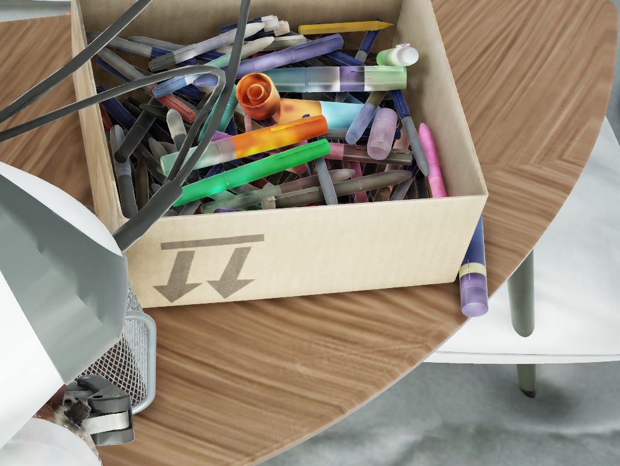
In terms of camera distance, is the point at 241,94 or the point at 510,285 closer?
the point at 241,94

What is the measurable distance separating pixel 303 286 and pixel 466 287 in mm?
108

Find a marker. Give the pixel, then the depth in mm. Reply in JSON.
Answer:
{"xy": [294, 83], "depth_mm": 1278}

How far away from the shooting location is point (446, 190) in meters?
1.266

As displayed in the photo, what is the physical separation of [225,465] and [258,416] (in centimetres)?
4.1

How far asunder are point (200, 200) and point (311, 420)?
0.517 ft

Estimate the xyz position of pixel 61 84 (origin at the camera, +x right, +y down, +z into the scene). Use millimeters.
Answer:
(-175, -104, 1330)

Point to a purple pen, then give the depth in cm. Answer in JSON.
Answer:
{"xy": [300, 55], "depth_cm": 128.3}

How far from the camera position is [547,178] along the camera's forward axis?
4.358 feet

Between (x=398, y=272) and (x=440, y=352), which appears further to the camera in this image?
(x=440, y=352)

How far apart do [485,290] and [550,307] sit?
478 mm

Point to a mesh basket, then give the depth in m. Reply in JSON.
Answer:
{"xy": [138, 325], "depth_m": 1.161}

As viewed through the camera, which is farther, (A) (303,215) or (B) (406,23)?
(B) (406,23)

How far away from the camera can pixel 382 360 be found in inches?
48.49

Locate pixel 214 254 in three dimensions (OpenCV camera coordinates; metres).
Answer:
(-0.060, 0.013, 1.188)

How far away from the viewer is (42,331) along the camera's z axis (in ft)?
2.649

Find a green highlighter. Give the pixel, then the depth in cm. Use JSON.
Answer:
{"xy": [228, 180], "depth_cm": 120.9}

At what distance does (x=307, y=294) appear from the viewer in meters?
1.250

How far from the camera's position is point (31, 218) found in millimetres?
805

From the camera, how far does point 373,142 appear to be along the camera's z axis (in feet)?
4.091

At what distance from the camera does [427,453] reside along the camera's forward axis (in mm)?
1737
